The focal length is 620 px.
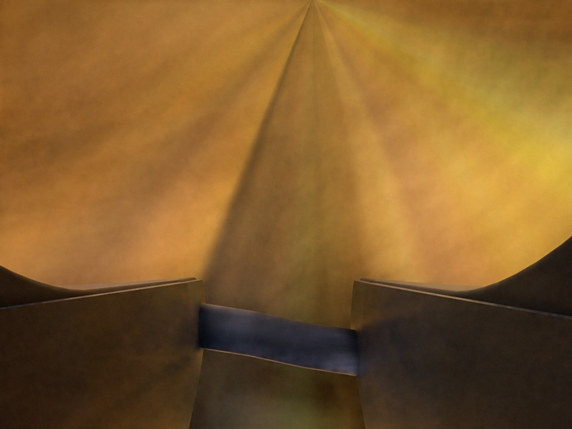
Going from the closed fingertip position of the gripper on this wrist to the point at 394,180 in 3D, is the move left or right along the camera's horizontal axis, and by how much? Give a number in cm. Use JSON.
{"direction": "right", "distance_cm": 2.8}

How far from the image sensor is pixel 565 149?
0.136 m

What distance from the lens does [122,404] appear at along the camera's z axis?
6.7 centimetres

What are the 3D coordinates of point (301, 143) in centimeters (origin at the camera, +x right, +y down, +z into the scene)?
(0.4, -1.7, 15.1)

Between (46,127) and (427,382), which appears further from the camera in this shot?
(46,127)

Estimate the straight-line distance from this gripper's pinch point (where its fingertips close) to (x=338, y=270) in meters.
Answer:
0.028

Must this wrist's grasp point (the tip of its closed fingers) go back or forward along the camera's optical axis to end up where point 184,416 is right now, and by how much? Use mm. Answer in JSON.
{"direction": "back", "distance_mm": 20}

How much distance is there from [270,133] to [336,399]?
6.4 cm

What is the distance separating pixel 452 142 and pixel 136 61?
79 millimetres

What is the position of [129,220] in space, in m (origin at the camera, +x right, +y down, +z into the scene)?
(-0.037, 0.002, 0.148)

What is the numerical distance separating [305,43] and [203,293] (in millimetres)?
70

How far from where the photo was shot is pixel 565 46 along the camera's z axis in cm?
13.7

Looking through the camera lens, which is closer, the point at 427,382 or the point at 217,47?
the point at 427,382

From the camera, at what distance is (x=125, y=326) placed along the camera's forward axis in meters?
0.067

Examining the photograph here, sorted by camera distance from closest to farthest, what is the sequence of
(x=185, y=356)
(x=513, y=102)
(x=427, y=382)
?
(x=427, y=382) → (x=185, y=356) → (x=513, y=102)

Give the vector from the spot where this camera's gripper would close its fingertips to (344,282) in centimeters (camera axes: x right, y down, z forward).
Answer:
(1.6, -0.1, 2.3)

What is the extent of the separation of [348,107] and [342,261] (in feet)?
0.122

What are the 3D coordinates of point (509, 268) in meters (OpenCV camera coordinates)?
(0.049, 0.012, 0.135)

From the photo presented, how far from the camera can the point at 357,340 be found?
11.2cm

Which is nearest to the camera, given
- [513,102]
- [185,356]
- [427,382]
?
[427,382]

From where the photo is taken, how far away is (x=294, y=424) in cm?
13.2

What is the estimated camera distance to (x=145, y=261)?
146 millimetres

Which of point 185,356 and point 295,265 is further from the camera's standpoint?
point 295,265

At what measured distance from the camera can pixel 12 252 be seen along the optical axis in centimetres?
14.0

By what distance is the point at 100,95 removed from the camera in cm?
15.3

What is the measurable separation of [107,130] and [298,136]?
47 millimetres
